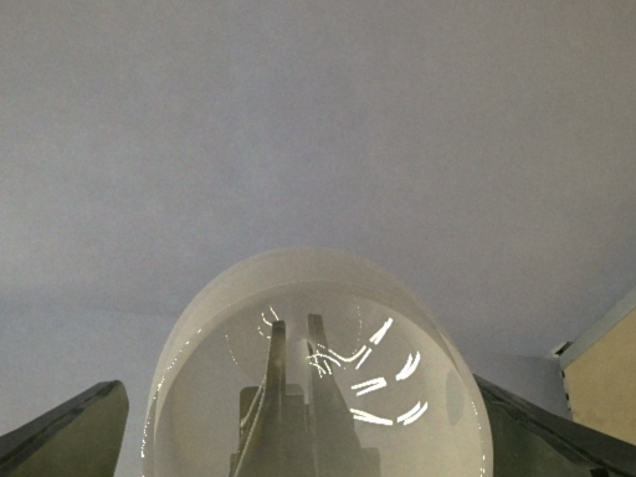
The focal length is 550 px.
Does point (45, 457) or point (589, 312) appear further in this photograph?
point (589, 312)

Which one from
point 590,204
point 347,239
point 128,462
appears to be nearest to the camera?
point 590,204

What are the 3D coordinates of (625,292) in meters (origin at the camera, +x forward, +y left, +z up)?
(0.615, -0.335, -0.059)

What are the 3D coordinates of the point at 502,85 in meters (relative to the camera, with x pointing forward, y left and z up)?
(0.396, -0.132, 0.110)

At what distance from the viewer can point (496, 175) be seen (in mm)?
477

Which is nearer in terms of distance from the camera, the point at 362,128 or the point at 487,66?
the point at 487,66

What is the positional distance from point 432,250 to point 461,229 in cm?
4.6

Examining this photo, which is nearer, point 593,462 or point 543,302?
point 593,462

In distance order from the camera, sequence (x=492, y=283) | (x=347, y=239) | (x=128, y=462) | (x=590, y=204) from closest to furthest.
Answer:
1. (x=590, y=204)
2. (x=347, y=239)
3. (x=492, y=283)
4. (x=128, y=462)

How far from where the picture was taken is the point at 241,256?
0.63 m

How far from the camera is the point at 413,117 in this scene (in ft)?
1.41

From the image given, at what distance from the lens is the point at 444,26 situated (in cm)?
36.1

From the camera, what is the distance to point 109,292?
2.431ft

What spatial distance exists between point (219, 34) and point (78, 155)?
0.21 meters

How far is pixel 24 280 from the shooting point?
0.73m

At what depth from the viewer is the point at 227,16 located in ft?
1.20

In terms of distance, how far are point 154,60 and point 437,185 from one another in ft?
0.86

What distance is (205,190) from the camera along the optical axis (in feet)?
1.74

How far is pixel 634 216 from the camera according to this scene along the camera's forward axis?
506mm

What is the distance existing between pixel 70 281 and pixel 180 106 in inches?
15.57

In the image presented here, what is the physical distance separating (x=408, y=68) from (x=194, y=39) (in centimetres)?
15.3

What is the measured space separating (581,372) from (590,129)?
35.4cm

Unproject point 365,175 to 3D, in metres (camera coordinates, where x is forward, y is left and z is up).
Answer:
(0.492, -0.042, 0.056)
